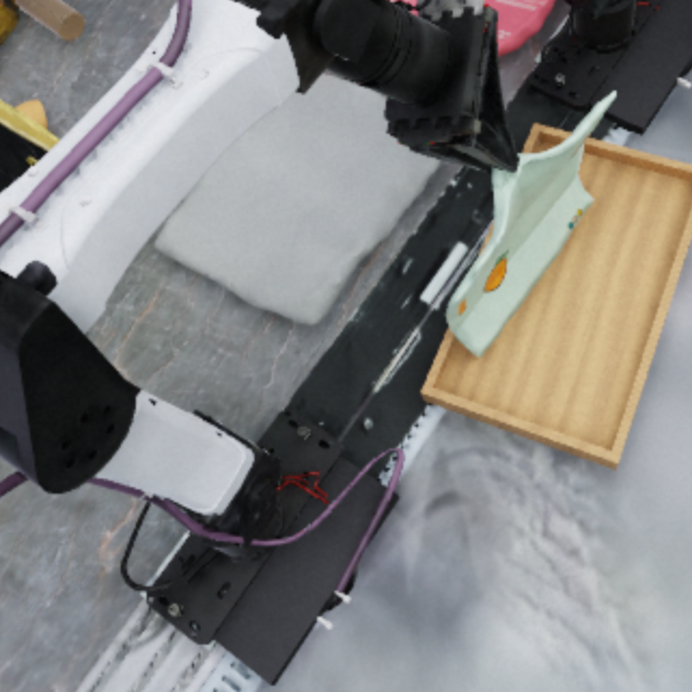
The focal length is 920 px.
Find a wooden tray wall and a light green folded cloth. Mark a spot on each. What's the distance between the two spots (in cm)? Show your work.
Wooden tray wall: at (639, 380), depth ≈ 80.1 cm
Light green folded cloth: at (550, 182), depth ≈ 80.2 cm
Gap in the image plane ≈ 18.8 cm
Depth gap = 80.2 - 80.1 = 0.1 cm
Total distance = sqrt(gap in the image plane^2 + depth gap^2) = sqrt(18.8^2 + 0.1^2) = 18.8 cm
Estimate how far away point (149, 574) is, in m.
0.811
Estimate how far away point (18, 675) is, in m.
0.787
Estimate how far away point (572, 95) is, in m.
0.954
